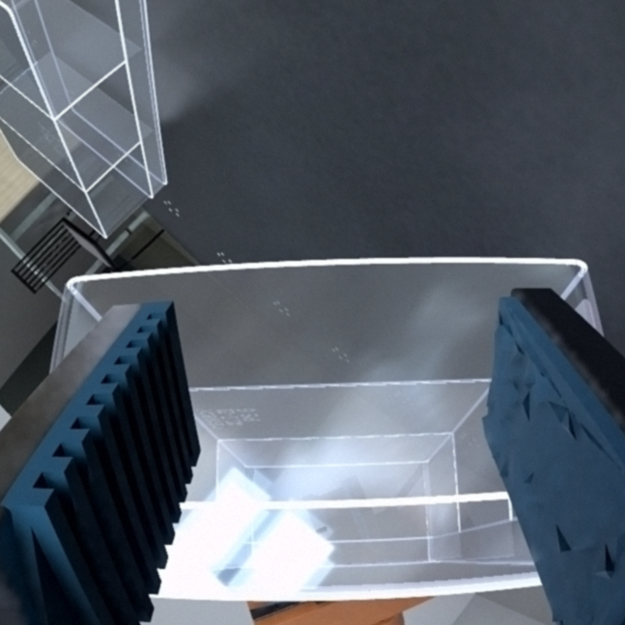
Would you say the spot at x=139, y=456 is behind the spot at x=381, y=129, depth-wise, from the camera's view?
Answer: No
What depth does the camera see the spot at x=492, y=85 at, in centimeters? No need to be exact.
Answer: 13 cm, roughly.
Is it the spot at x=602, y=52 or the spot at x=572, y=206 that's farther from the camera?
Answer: The spot at x=572, y=206 is further away.
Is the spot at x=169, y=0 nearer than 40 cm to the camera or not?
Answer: Yes
